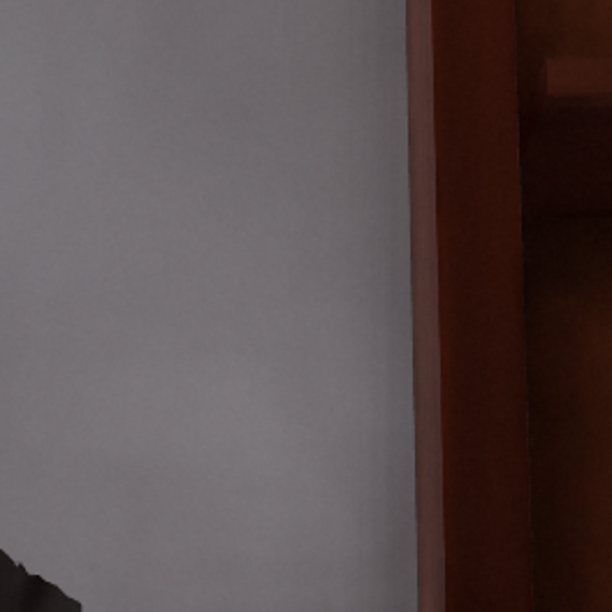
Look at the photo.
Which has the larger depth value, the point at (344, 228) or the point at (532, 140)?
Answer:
point at (344, 228)
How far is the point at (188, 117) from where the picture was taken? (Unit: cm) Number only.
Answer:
18.2
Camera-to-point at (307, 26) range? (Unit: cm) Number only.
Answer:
18.3
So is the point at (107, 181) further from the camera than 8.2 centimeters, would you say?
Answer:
Yes
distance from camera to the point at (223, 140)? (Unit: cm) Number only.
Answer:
18.1
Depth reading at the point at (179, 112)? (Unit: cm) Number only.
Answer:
18.2
